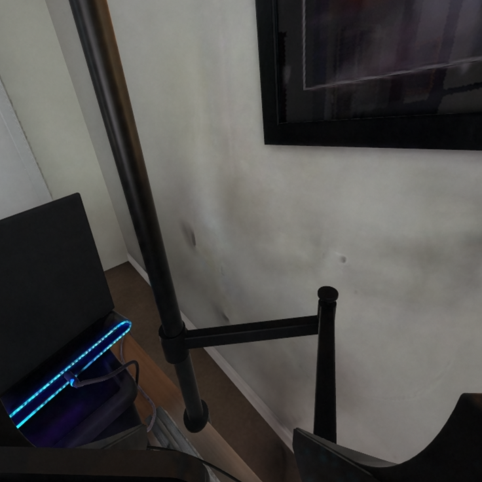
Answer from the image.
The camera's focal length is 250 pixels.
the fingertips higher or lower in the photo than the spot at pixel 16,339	lower
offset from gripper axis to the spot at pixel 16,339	left 27 cm, then down 9 cm
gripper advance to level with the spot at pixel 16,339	19 cm
